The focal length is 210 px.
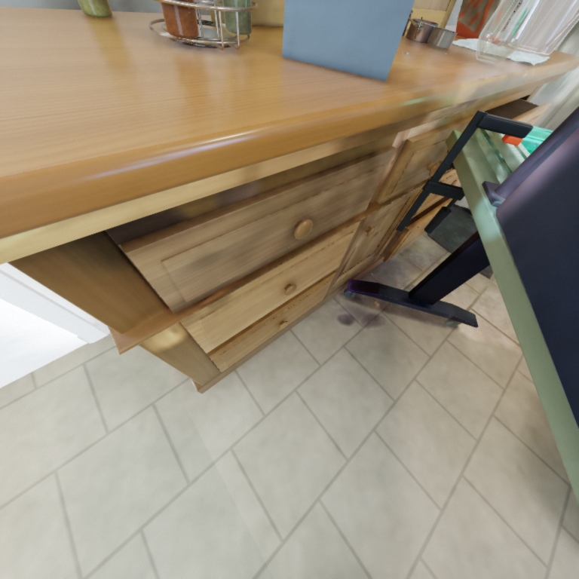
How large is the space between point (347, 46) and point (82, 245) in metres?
0.435

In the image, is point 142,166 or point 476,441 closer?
point 142,166

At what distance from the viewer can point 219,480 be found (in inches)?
28.14

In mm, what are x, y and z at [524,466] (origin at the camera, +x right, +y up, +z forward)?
(920, -693, 830)

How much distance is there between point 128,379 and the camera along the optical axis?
0.845 m

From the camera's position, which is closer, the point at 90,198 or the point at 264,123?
the point at 90,198

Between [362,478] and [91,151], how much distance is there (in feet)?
3.483

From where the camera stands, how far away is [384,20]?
0.917ft

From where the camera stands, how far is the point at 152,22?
327mm

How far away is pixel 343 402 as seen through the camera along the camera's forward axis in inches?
34.79

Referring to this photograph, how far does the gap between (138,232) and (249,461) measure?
84.5cm

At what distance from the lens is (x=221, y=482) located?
0.712m

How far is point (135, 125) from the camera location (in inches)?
6.81

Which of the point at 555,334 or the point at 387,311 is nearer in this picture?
the point at 555,334

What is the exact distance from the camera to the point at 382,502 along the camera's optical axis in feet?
2.391

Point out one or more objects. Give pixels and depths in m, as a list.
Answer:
- wire spice rack (222, 41): 0.295 m
- drawer (278, 227): 0.368 m

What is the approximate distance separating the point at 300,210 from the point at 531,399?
1401 mm

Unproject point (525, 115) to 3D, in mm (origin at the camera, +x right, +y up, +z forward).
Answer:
(782, 575, 701)
